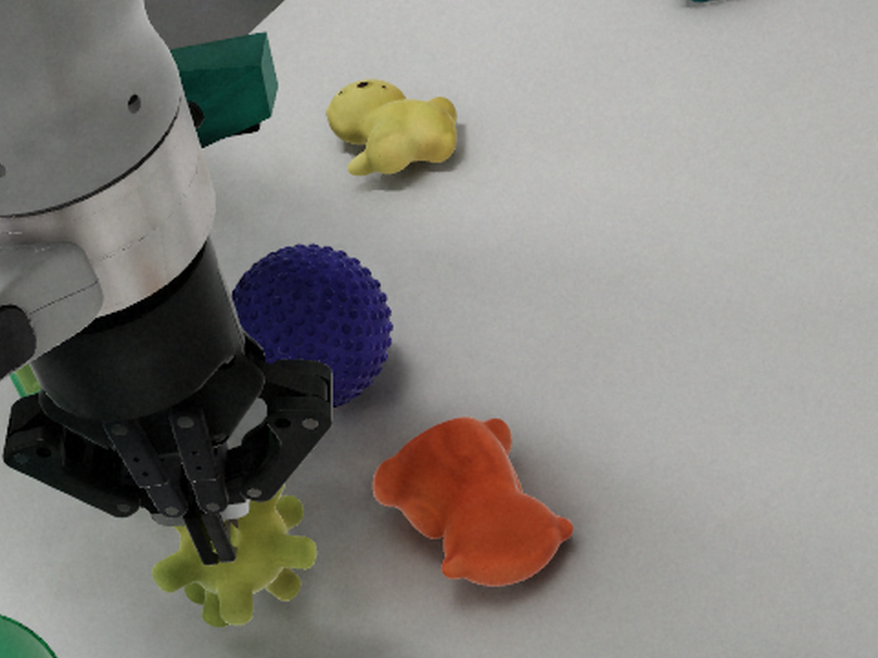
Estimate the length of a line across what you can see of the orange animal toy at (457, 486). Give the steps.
Real span ≈ 8.1 cm
Opposite edges: (422, 432), (521, 581)
Apparent span = √((521 − 422)² + (581 − 432)²) = 179 px
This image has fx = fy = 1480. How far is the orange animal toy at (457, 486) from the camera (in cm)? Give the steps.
Depth = focal length × real span / apparent span = 1480 × 8.1 / 179 = 67.0 cm
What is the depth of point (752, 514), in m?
0.656
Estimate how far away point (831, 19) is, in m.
0.886
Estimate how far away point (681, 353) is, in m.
0.733
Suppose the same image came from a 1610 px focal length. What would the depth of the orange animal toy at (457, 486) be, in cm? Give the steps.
Depth = focal length × real span / apparent span = 1610 × 8.1 / 179 = 72.9 cm
